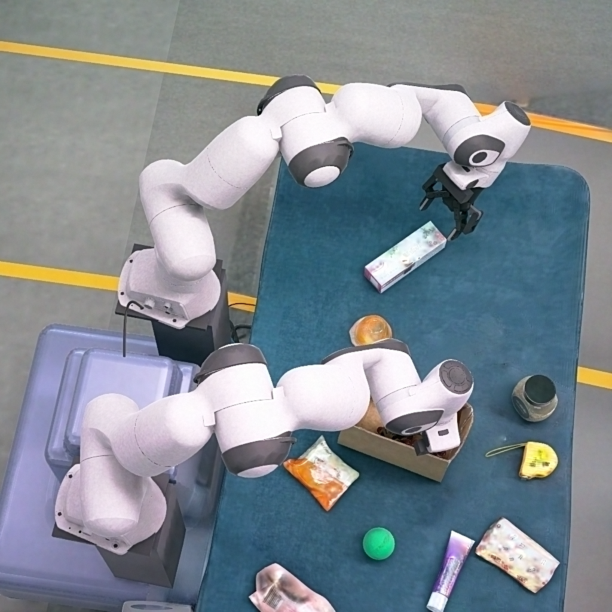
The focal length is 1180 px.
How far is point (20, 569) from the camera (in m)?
2.793
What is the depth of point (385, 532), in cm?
235.5
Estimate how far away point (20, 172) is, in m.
3.571
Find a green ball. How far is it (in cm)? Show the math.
Pixel: (378, 538)
Endpoints: (362, 543), (394, 543)
Apparent size = 394 - 362 = 32 px
True size ≈ 6.2 cm
Distance = focal length * true size / apparent size = 1180 * 6.2 / 32 = 228.6 cm
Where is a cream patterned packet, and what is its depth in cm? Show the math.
Pixel: (531, 572)
Endpoints: (485, 532), (551, 577)
Apparent size = sqrt((551 - 485)^2 + (577 - 532)^2) = 80 px
True size ≈ 15.3 cm
Distance = focal length * true size / apparent size = 1180 * 15.3 / 80 = 225.7 cm
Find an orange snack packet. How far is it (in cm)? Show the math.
Pixel: (320, 477)
Endpoints: (304, 452), (343, 492)
Apparent size = sqrt((343 - 304)^2 + (492 - 452)^2) = 56 px
True size ≈ 11.5 cm
Distance = focal length * true size / apparent size = 1180 * 11.5 / 56 = 242.3 cm
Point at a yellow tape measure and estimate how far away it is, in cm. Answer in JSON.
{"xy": [532, 465], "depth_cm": 244.2}
